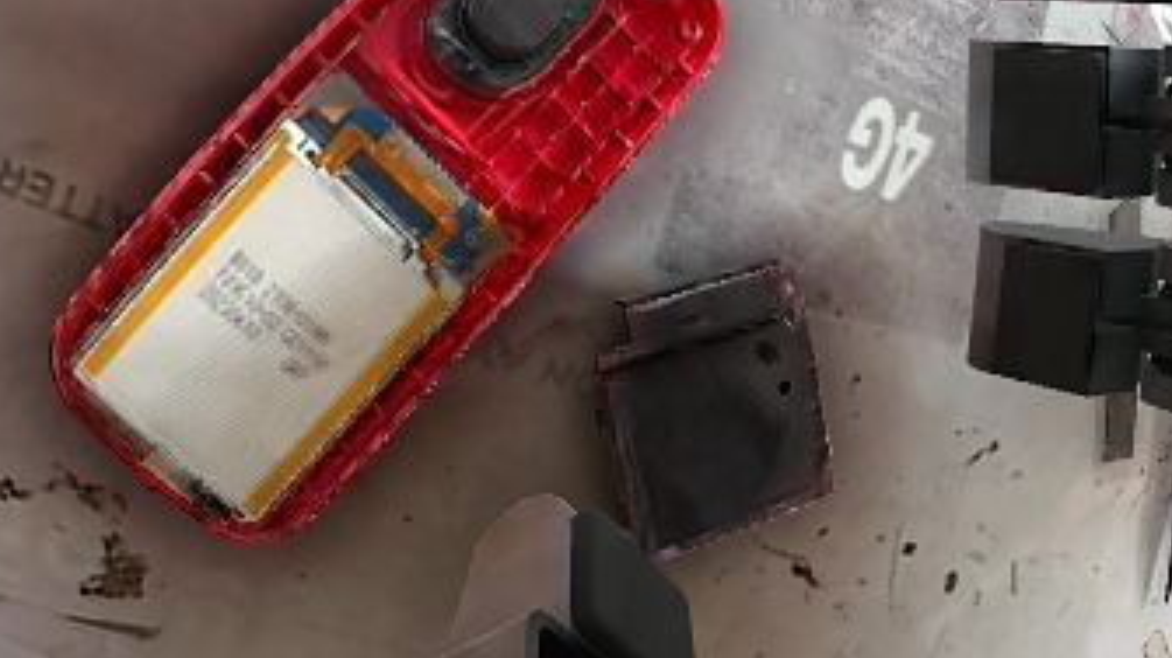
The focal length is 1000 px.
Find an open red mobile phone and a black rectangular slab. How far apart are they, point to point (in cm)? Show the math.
Open red mobile phone: at (267, 274), depth ≈ 13.2 cm
Black rectangular slab: at (683, 442), depth ≈ 16.0 cm
Difference across the image ≈ 6.6 cm
Depth difference = 16.0 − 13.2 = 2.8 cm
Total distance = √(difference across the image² + depth difference²) = √(6.6² + 2.8²) = 7.2 cm
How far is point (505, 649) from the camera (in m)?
0.093
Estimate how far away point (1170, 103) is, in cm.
13.1
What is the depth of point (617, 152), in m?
0.154
